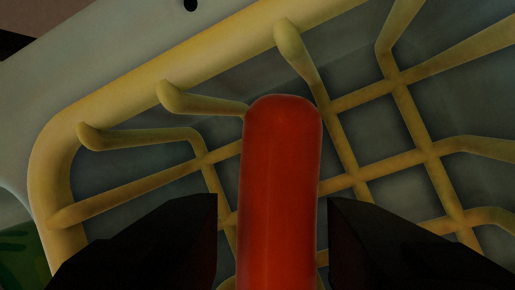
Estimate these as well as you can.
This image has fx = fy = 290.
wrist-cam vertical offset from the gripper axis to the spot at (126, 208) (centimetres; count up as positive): 0.4
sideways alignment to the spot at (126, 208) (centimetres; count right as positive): -5.1
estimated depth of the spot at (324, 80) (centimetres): 11.3
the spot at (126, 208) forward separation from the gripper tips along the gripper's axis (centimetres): 1.0
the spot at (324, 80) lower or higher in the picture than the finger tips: higher
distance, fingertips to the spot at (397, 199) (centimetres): 4.9
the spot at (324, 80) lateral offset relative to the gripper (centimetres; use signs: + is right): 2.1
